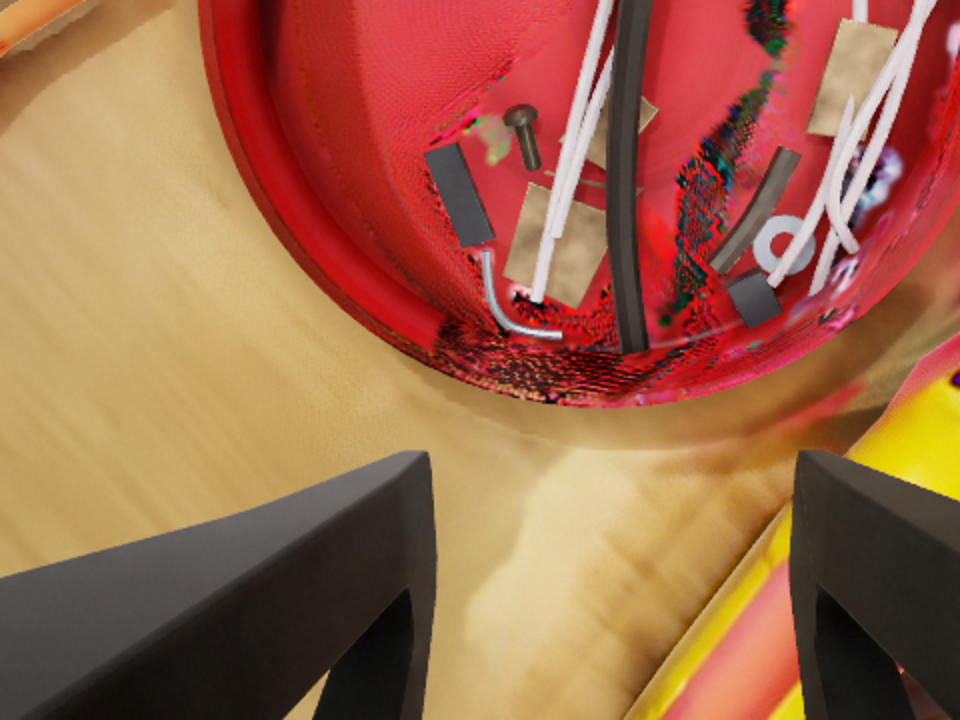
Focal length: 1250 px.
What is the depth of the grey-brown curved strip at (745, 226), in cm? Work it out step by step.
Physical size ≈ 2.2 cm
Edge pixels: (718, 271), (793, 150)
Size in the image = √((793 - 718)² + (271 - 150)²) = 142 px
Distance = focal length × physical size / size in the image = 1250 × 2.2 / 142 = 19.4 cm
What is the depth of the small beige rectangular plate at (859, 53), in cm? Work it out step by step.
Physical size ≈ 1.7 cm
Edge pixels: (832, 135), (869, 24)
Size in the image = √((869 - 832)² + (135 - 24)²) = 117 px
Distance = focal length × physical size / size in the image = 1250 × 1.7 / 117 = 18.2 cm
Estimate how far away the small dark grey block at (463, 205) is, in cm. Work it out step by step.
Physical size ≈ 1.6 cm
Edge pixels: (439, 146), (478, 243)
Size in the image = √((478 - 439)² + (243 - 146)²) = 105 px
Distance = focal length × physical size / size in the image = 1250 × 1.6 / 105 = 19.0 cm
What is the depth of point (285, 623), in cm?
7.0
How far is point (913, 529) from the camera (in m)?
0.077
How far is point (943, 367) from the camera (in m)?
0.188
